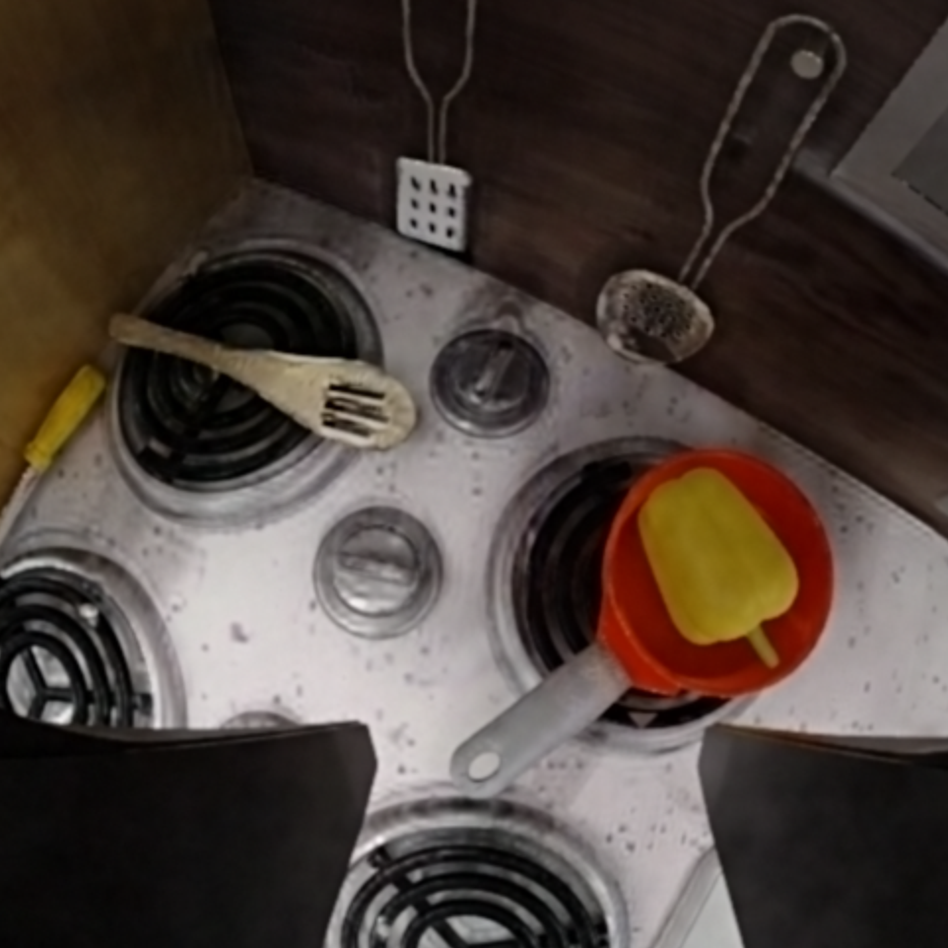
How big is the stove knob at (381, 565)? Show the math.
Physical size: about 3.5 cm
Opposite edges: (344, 603), (407, 540)
Apparent size = sqrt((407 - 344)^2 + (603 - 540)^2) = 89 px
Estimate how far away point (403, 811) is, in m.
0.21
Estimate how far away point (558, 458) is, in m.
0.26
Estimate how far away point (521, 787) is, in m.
0.23
